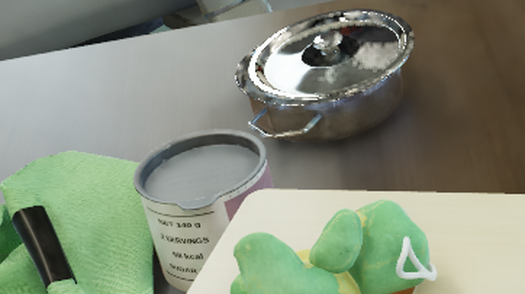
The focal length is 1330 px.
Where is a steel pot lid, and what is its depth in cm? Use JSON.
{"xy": [348, 42], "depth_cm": 77.3}
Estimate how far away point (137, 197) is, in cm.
68.8
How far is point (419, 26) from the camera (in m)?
0.851
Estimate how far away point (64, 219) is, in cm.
66.2
